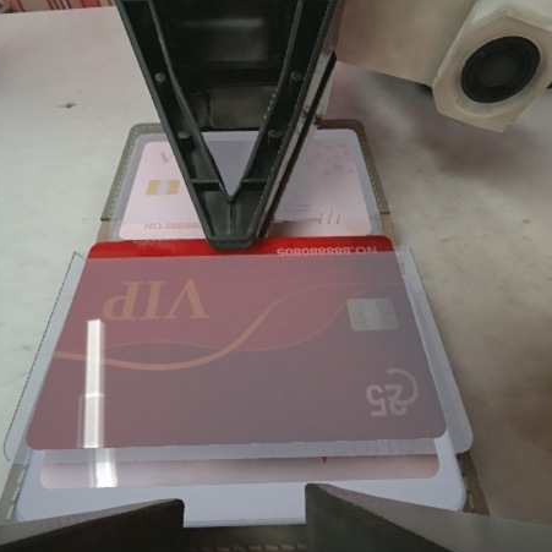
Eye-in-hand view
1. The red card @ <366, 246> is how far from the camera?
Close to 8.4 centimetres.
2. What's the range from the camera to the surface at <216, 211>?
Looks like 8.3 centimetres.
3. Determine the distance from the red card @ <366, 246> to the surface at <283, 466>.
About 6.0 centimetres, straight-line.
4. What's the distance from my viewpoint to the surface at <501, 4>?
Somewhere near 9.3 centimetres.
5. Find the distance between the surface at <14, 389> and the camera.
7.6 centimetres or so.
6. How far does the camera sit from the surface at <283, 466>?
It's about 5.7 centimetres away.
